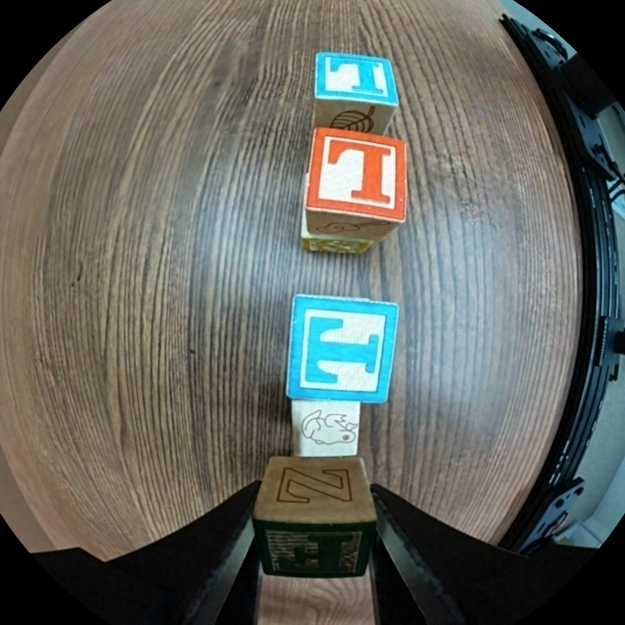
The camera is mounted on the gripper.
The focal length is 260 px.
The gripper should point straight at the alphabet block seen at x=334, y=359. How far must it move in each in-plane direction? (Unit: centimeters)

0.5 right; 4.2 up

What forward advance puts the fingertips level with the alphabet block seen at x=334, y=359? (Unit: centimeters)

0.6

